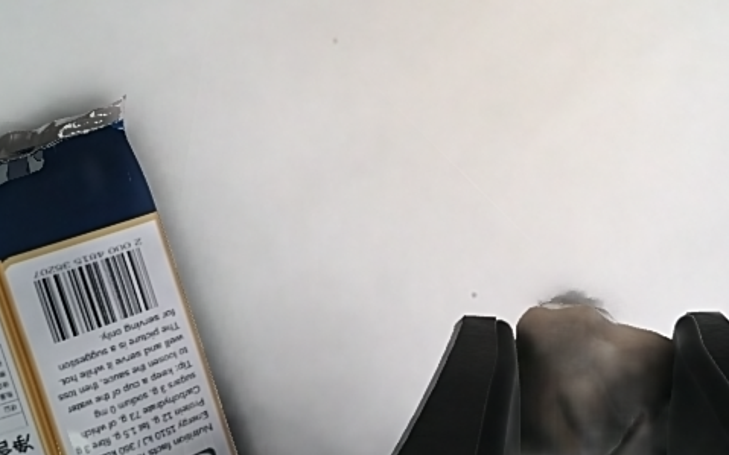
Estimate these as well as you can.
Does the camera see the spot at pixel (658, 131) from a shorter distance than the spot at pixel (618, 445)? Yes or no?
No
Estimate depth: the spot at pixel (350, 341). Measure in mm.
290 millimeters
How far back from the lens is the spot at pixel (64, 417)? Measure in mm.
269 millimeters
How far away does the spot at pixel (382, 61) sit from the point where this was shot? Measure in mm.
276 millimeters
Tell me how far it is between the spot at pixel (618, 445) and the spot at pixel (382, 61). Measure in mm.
210 millimeters
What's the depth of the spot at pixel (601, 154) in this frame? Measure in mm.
280 millimeters
